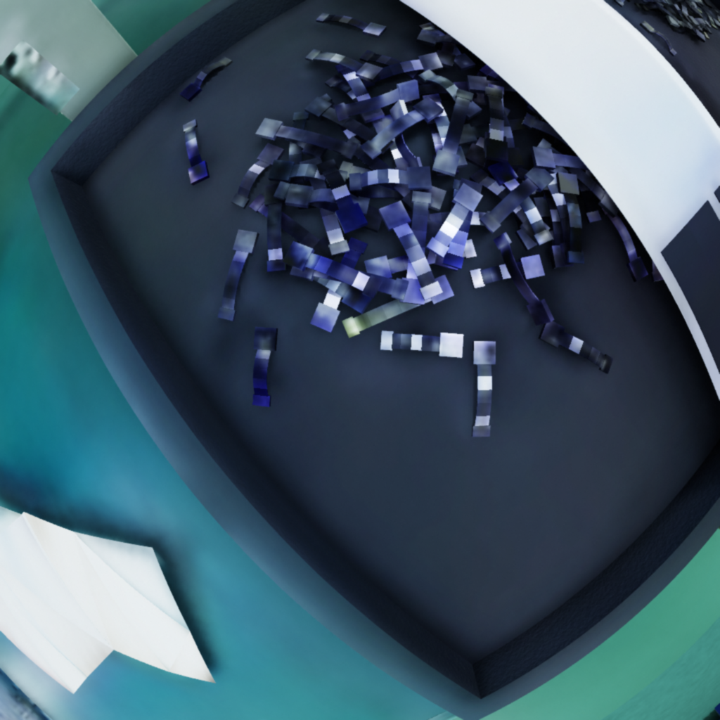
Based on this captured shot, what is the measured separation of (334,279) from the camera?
10.8 centimetres

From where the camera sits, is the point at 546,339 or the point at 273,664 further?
the point at 273,664

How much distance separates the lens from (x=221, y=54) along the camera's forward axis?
11.6cm

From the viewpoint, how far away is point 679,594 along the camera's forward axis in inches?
30.06

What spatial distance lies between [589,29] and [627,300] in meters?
0.109

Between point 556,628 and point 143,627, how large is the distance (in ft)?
0.612

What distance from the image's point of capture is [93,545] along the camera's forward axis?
0.415 feet

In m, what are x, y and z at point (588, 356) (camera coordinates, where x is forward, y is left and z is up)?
(0.109, -0.076, 0.001)

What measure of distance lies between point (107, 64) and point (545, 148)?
0.559 feet

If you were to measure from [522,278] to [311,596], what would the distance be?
4.57 inches

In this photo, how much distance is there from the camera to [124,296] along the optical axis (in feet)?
0.366

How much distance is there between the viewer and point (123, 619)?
12.8cm

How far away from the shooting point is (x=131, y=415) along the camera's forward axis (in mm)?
141

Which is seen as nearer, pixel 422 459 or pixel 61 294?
pixel 422 459

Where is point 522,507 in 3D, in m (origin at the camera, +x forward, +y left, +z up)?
(0.115, -0.056, -0.051)

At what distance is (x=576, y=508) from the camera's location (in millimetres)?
113

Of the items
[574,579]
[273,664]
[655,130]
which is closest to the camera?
[655,130]
